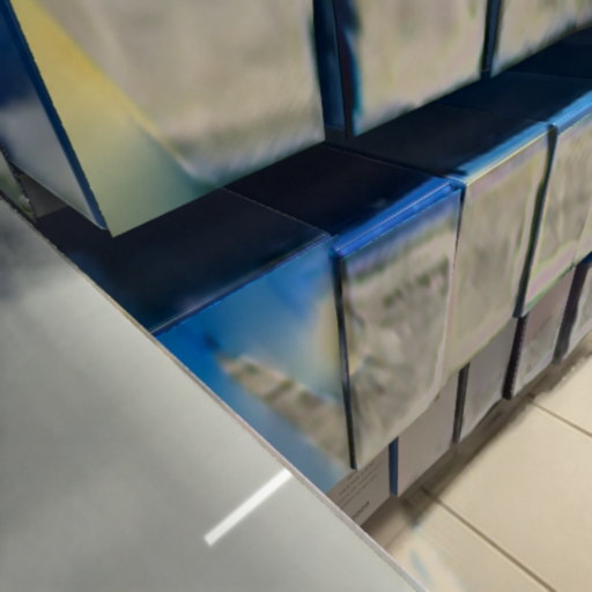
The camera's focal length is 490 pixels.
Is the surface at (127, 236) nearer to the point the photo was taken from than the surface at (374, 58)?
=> No.
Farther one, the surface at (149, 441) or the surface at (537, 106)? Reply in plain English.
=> the surface at (537, 106)
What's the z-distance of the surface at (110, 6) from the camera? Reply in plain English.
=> Somewhere near 17.5 centimetres.
